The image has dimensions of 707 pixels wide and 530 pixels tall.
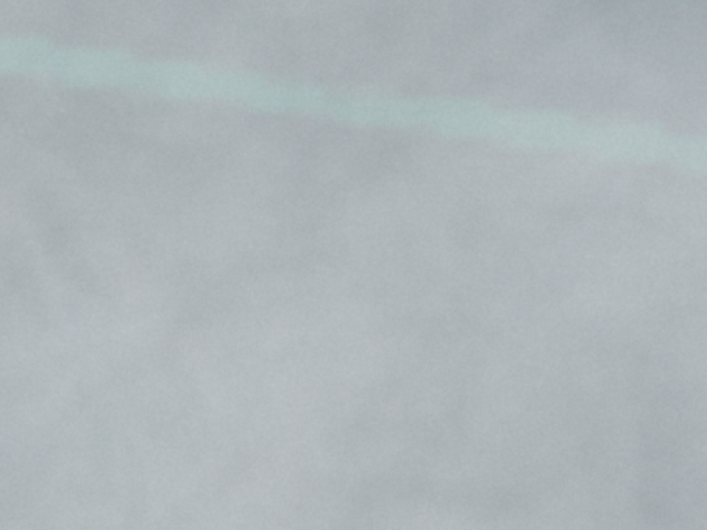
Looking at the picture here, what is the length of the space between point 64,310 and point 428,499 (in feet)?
0.24

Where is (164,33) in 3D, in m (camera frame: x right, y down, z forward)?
(-0.030, -0.037, 0.261)

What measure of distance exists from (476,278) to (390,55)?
0.136 feet

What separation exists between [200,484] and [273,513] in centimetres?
1.4

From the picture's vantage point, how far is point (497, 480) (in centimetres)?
28.9

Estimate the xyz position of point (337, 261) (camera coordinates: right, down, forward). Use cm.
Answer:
(-0.3, -0.1, 27.5)

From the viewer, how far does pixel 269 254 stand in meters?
0.27

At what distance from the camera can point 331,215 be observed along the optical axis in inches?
10.73

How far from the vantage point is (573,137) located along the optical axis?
0.899 feet

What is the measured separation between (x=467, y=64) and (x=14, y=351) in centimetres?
8.9

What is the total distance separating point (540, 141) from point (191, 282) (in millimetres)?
63

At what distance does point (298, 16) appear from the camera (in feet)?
0.86

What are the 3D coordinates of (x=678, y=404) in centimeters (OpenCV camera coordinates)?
(5.8, 2.5, 28.9)

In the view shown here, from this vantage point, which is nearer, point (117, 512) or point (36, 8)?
point (36, 8)

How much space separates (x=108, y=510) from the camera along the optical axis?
0.922ft

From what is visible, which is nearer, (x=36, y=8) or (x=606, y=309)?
(x=36, y=8)

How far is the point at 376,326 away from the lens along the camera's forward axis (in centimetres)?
27.9

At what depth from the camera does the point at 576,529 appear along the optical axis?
0.29 m

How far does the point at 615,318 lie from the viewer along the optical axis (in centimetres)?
28.4

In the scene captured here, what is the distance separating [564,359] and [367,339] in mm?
35
